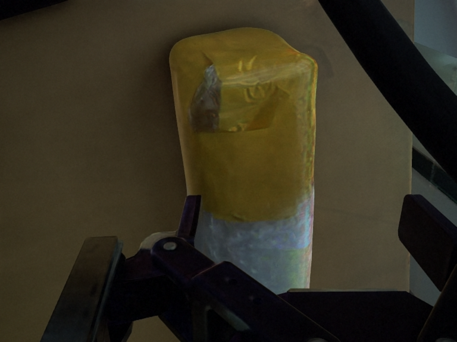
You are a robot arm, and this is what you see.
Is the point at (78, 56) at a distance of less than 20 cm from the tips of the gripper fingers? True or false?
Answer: True.
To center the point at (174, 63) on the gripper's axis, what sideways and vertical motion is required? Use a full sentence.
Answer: Relative to where the gripper currently aims, the point at (174, 63) lies 5.7 cm to the left and 6.1 cm up.
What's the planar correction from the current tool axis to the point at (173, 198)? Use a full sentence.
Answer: Aligning the claw with the point at (173, 198) in the end effector's frame takes 6.9 cm to the left and 3.0 cm down.
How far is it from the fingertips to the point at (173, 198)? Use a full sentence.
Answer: Measured at the fingertips, my distance to the point at (173, 198) is 10.0 cm.
